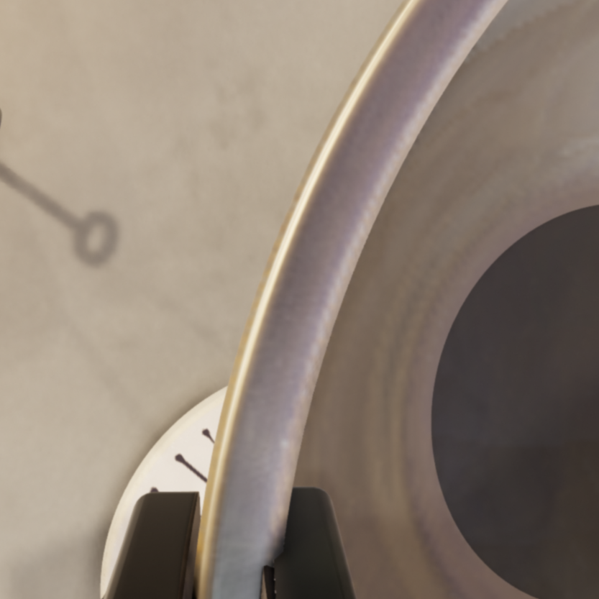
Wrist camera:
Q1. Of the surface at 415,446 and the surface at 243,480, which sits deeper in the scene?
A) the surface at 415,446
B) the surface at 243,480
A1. A) the surface at 415,446

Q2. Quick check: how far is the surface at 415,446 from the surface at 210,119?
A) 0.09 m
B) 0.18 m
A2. A) 0.09 m

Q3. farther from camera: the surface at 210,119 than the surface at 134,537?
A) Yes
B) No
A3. A) Yes

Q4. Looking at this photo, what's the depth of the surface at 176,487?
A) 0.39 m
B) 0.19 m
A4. B) 0.19 m

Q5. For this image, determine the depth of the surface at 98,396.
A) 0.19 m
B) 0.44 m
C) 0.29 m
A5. A) 0.19 m

